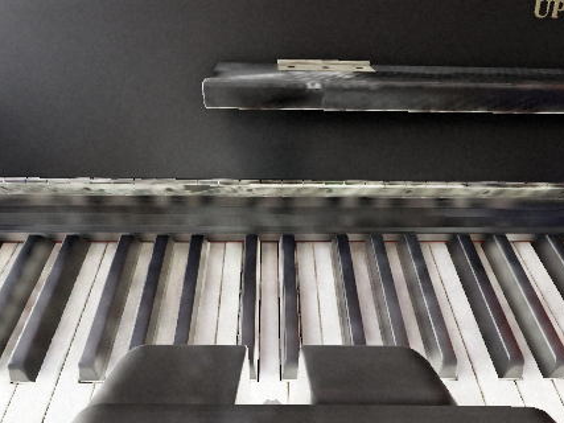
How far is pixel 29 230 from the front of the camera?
0.665 ft

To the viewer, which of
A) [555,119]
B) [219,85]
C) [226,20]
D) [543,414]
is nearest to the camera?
[543,414]

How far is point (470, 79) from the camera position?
13.9 cm

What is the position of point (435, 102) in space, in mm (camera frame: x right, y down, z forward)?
(67, -48, 124)

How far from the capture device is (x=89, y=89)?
153 mm

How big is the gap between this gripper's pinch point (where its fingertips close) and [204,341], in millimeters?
67

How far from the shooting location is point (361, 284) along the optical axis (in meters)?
0.209

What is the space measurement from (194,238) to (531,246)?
269 millimetres

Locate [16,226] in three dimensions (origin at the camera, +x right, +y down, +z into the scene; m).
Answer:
(-0.197, 0.011, 0.202)

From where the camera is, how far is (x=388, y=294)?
0.631 ft

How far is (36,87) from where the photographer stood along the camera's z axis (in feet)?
0.497

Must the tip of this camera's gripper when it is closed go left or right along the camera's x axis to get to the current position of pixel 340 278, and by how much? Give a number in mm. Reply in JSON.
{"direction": "right", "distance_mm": 47}

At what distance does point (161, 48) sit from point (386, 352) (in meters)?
0.174

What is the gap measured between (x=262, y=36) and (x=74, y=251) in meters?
0.198

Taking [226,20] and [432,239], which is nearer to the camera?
[226,20]

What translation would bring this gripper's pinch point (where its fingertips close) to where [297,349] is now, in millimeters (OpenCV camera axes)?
(15, -11, 36)

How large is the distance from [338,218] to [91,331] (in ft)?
0.588

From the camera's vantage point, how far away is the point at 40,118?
0.509 feet

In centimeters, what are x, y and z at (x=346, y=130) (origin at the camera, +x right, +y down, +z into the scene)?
(3.8, -4.8, 16.6)

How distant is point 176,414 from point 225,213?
0.572ft

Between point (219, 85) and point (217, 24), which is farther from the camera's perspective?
point (217, 24)

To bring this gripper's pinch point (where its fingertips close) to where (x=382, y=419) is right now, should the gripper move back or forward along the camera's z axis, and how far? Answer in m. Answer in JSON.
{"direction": "back", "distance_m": 0.102}

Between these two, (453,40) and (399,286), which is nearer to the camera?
(453,40)

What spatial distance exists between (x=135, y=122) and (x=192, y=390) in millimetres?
160

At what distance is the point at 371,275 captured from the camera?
0.211 m

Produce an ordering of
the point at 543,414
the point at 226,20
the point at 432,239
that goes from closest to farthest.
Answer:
the point at 543,414 < the point at 226,20 < the point at 432,239

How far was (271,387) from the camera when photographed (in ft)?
0.557
